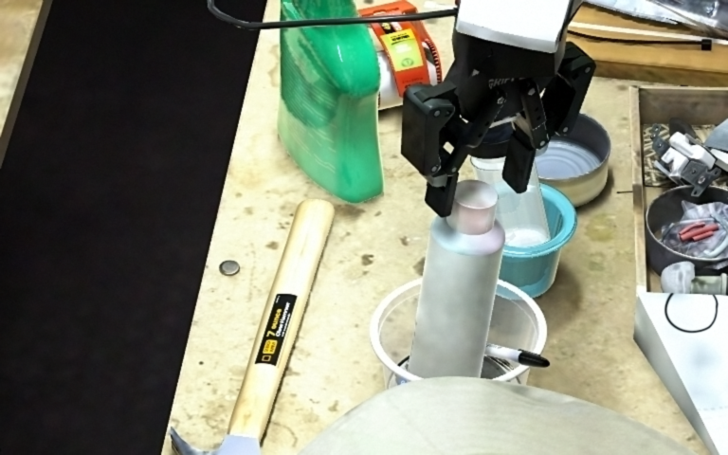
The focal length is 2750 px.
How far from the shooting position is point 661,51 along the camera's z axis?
2.219m

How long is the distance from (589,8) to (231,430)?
554mm

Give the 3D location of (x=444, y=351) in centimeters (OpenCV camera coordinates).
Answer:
(5.5, 8.5, 189.7)

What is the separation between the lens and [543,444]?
181.2 cm

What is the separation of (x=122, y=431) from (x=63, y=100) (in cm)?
62.6

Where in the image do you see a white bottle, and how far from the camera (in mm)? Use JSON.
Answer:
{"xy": [457, 262], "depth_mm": 1850}

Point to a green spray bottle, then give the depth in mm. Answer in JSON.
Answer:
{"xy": [336, 87], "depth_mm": 2044}

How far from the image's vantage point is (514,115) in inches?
71.28

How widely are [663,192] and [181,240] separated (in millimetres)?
1480

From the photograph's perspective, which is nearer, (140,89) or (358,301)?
(358,301)

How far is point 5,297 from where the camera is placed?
338.4 cm

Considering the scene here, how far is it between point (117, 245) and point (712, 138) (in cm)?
146.8

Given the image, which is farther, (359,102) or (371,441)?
(359,102)

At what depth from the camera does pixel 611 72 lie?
7.274ft

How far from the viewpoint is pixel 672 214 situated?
2.084 metres

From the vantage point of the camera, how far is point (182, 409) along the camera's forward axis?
1.948 metres

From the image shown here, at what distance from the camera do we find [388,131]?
2.174 m

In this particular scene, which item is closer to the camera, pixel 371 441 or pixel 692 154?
pixel 371 441

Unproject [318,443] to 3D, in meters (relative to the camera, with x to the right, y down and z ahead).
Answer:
(-0.031, 0.145, 1.844)

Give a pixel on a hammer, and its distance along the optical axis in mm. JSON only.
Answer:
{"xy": [305, 247], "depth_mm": 2043}
